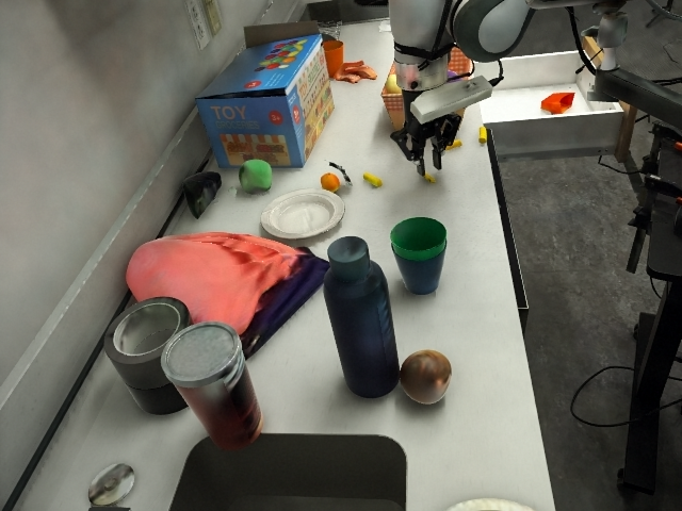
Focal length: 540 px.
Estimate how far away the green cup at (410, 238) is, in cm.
77.0
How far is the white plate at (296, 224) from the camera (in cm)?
97.4
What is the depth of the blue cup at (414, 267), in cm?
75.6
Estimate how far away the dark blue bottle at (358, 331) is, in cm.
62.1
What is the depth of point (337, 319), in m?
0.598
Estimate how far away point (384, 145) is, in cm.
116.9
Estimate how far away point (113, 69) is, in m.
0.913
